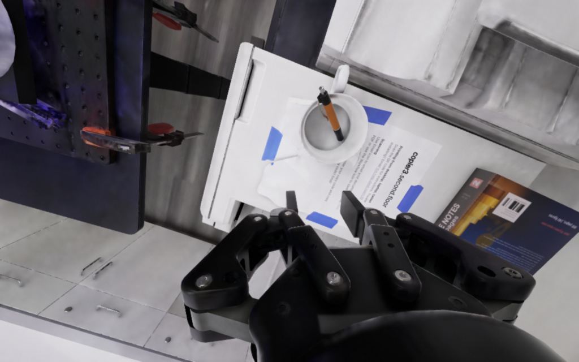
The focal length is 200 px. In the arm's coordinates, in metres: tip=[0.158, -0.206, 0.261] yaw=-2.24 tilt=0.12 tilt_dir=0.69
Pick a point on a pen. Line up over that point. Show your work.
Pen: at (335, 124)
Going straight down, the gripper lands at: (310, 154)
Gap right in the image ≈ 0.031 m
Gap up in the image ≈ 0.058 m
Image right, in the arm's axes = (cos(yaw), sin(yaw)) = (cos(-2.24), sin(-2.24)) = (-0.620, -0.784)
Image up, in the arm's axes = (-sin(yaw), cos(yaw)) = (0.784, -0.620)
Move = gap right * image right + gap up * image up = 0.031 * (-0.620, -0.784) + 0.058 * (0.784, -0.620) = (0.026, -0.060) m
Goal = tip + move = (0.158, -0.206) + (0.026, -0.060) = (0.184, -0.266) m
Length of the move = sqrt(0.026^2 + (-0.060)^2) = 0.065 m
Lined up to begin with (within 0.02 m)? 0.065 >= 0.02, so no
